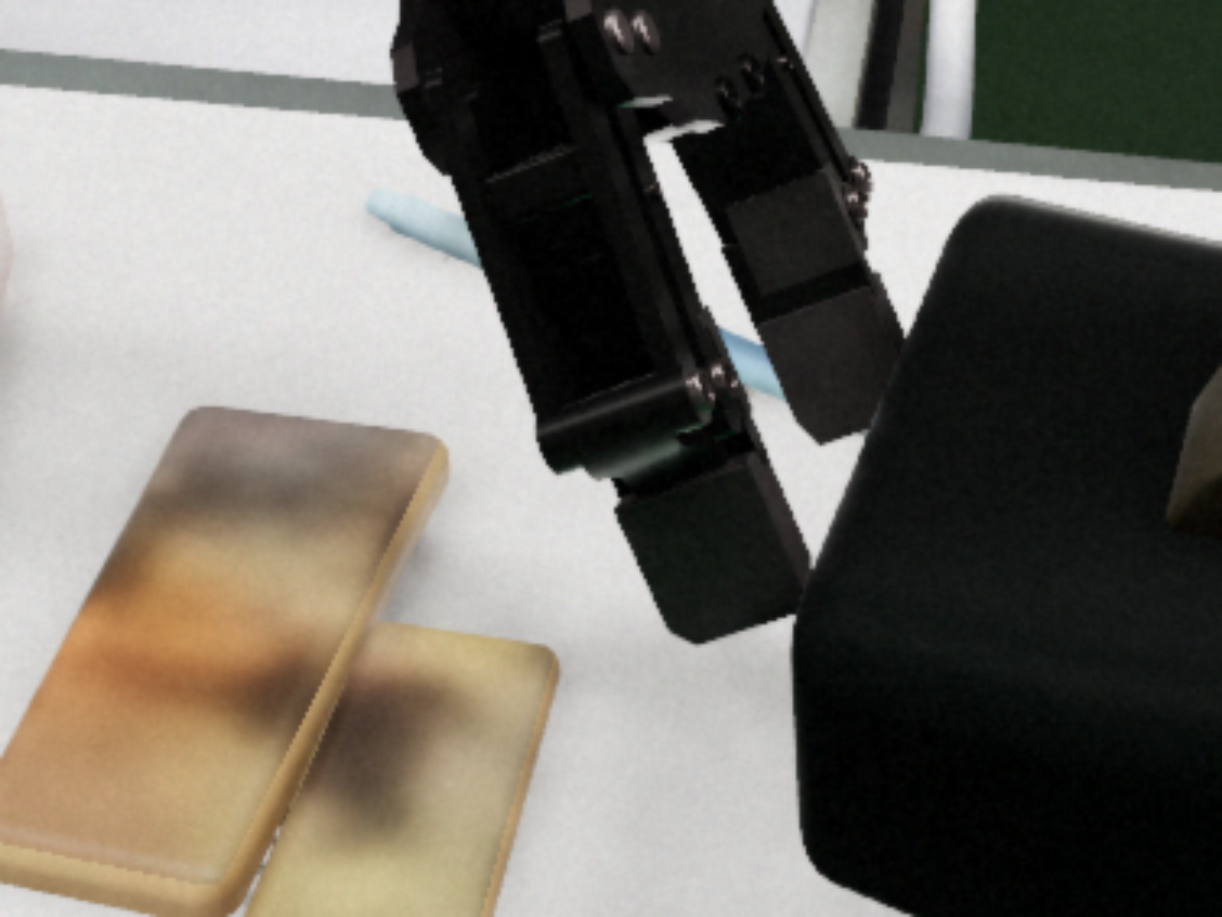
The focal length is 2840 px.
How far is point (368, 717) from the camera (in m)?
0.440
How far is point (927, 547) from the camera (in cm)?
32.8
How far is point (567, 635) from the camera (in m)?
0.463
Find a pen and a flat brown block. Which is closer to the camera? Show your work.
Pen: pixel (430, 232), depth: about 54.8 cm
Flat brown block: pixel (251, 658), depth: about 44.5 cm
Compare the depths: 44.5 < 54.8
Closer to the camera: flat brown block
